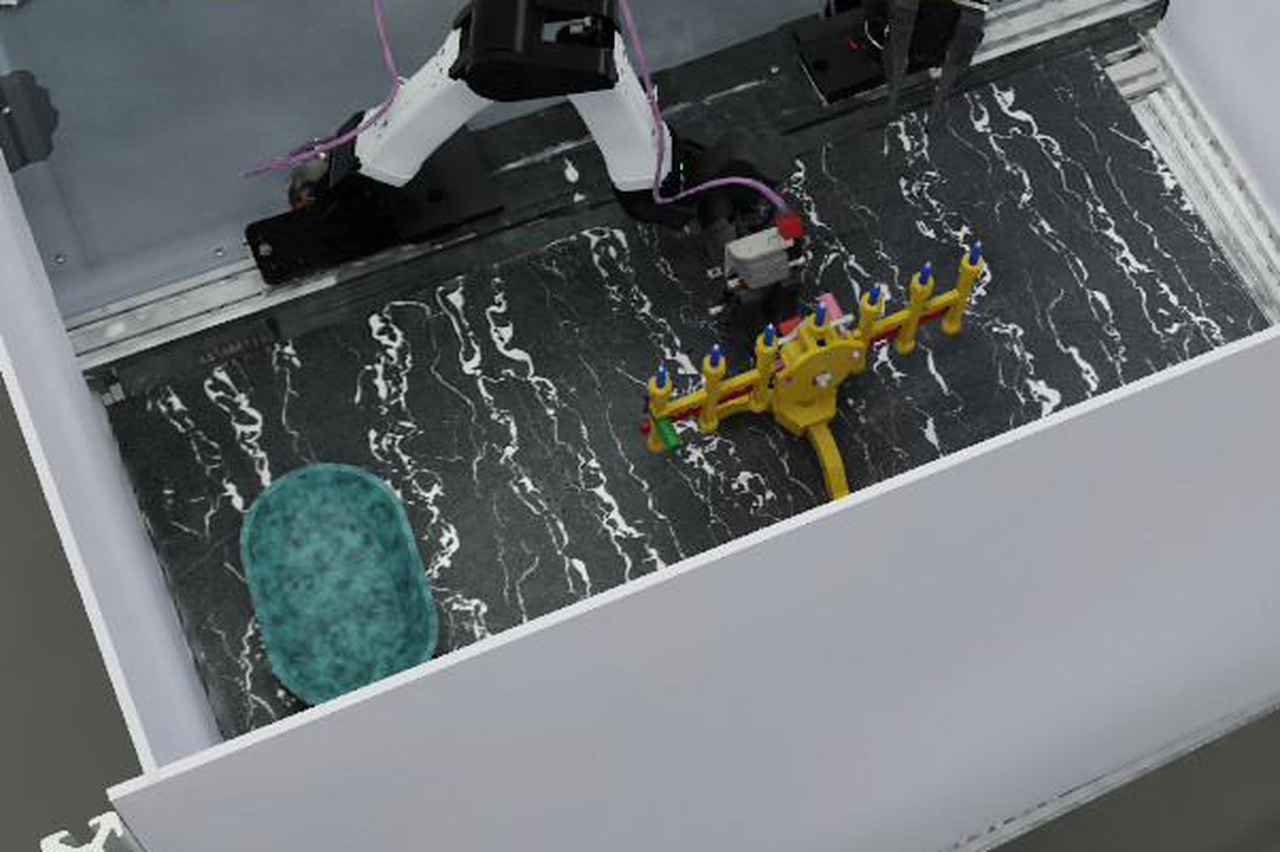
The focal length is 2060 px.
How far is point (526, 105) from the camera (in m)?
2.170
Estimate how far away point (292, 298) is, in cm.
203.9
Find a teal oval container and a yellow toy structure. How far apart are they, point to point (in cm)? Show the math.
Teal oval container: pixel (328, 566), depth ≈ 190.7 cm
Yellow toy structure: pixel (872, 300), depth ≈ 185.2 cm
Difference across the image ≈ 55.9 cm
Depth difference = 190.7 - 185.2 = 5.5 cm
Distance = √(difference across the image² + depth difference²) = √(55.9² + 5.5²) = 56.2 cm
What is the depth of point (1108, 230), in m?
2.177
